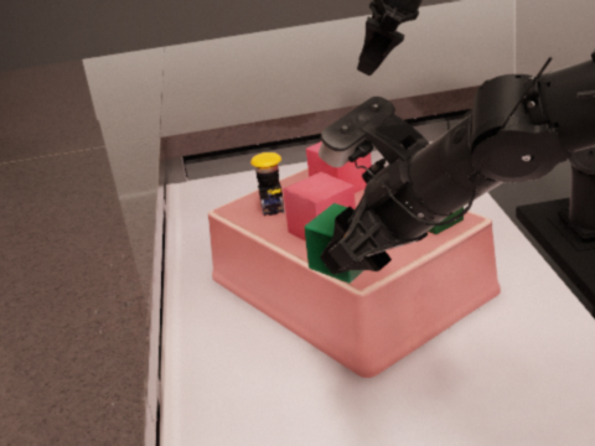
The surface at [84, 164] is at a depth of 124 centimeters.
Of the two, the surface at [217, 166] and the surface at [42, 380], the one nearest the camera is the surface at [42, 380].
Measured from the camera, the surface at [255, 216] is 99 centimeters away.
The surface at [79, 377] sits 75 centimeters from the camera.
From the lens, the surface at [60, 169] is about 123 centimeters away.
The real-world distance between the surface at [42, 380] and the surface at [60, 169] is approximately 55 centimeters.
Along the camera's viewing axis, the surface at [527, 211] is 114 centimeters out.
